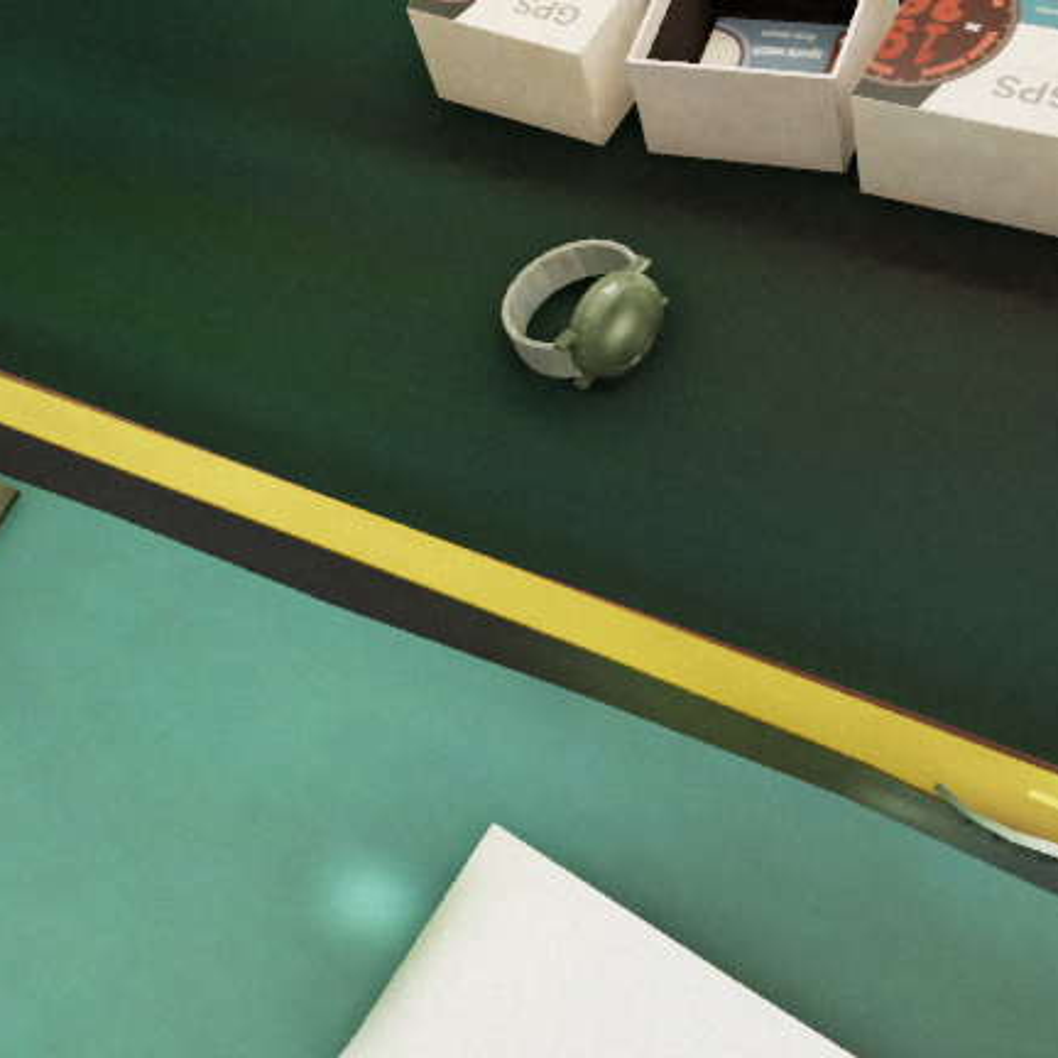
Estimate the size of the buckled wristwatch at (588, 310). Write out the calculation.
Physical span ≈ 6.5 cm
Endpoints: (516, 347), (651, 280)
Span in the image = sqrt((651 - 516)^2 + (347 - 280)^2) = 151 px
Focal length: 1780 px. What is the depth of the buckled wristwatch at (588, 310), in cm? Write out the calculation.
Depth = focal length * physical span / span in the image = 1780 * 6.5 / 151 = 76.6 cm
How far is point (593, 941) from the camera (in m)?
0.64
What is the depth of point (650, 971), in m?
0.63
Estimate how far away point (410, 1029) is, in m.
0.65
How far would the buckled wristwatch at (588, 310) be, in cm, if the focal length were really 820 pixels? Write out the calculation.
Depth = focal length * physical span / span in the image = 820 * 6.5 / 151 = 35.3 cm
